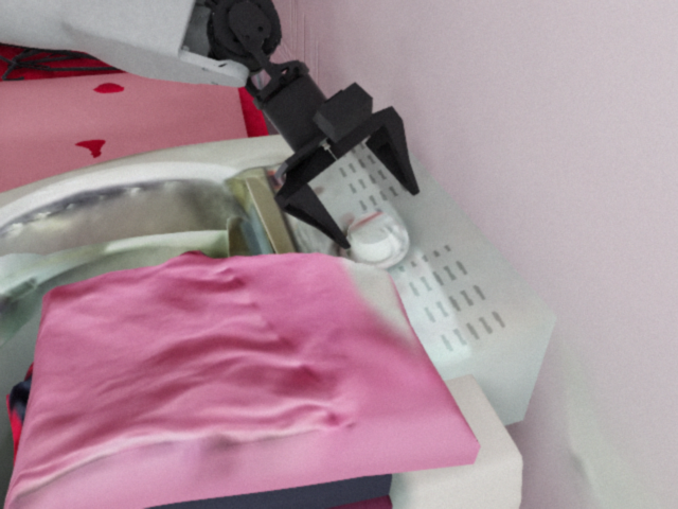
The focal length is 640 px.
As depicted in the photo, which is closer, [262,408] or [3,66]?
[262,408]

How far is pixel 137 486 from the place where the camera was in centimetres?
36.6

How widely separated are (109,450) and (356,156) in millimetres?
501

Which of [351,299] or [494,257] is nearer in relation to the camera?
[351,299]

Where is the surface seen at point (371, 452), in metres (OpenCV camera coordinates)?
(0.019, 0.119, 0.386)

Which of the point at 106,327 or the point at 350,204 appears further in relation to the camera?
the point at 350,204

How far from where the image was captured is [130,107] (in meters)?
1.147

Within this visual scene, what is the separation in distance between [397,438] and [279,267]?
171 millimetres

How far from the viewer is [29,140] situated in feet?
3.515

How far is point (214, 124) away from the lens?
111.3 cm

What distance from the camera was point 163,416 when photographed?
38.5 cm

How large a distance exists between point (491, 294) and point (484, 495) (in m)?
0.176

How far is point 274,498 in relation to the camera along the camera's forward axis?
0.424 meters

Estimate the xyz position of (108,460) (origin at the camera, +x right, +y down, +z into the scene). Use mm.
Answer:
(-131, 117, 364)

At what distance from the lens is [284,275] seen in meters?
0.495

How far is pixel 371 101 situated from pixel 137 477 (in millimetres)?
333

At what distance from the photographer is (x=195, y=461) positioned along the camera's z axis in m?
0.371
